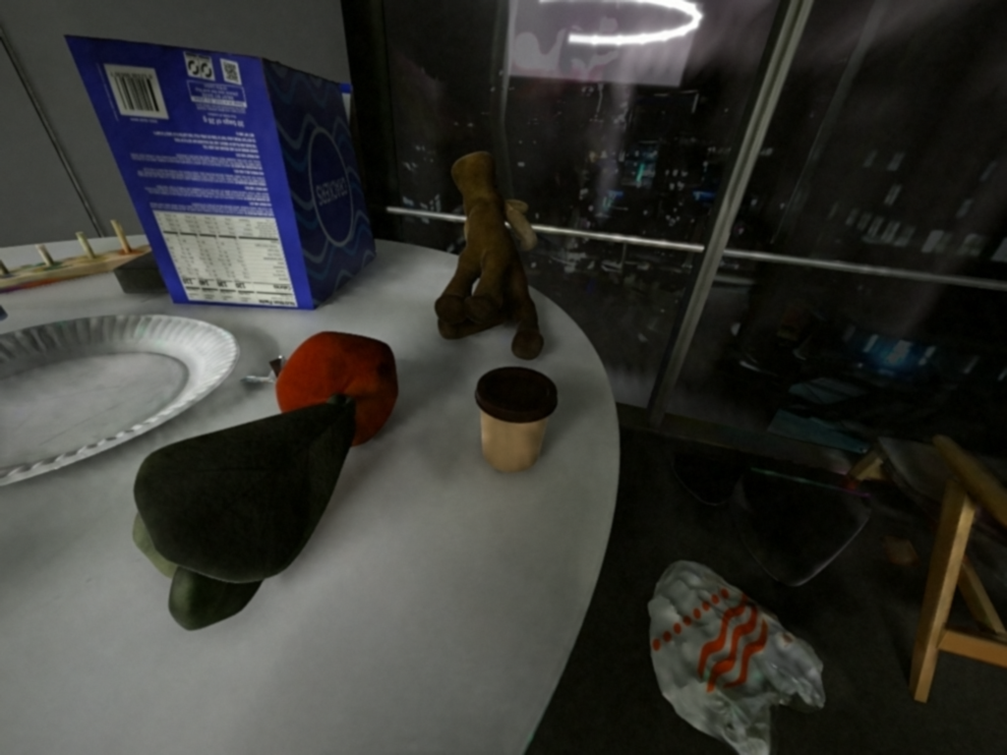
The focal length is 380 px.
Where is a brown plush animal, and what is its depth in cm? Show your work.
Pixel: (495, 261)
Endpoints: (478, 151), (489, 329)
Span in the image = √((489 - 478)² + (329 - 151)²) = 178 px
Real span ≈ 18.1 cm
Distance from the camera = focal length · real span / span in the image = 380 · 18.1 / 178 = 38.6 cm
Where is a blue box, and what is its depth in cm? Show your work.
Pixel: (190, 154)
Endpoints: (211, 305), (224, 52)
Span in the image = √((224 - 211)² + (305 - 52)²) = 253 px
Real span ≈ 24.2 cm
Distance from the camera = focal length · real span / span in the image = 380 · 24.2 / 253 = 36.3 cm
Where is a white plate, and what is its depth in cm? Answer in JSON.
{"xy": [42, 388], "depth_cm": 28.5}
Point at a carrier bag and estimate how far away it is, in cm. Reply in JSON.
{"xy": [709, 655], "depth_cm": 101.1}
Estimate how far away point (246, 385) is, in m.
0.31
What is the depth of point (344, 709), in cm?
14.3
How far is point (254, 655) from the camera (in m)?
0.16
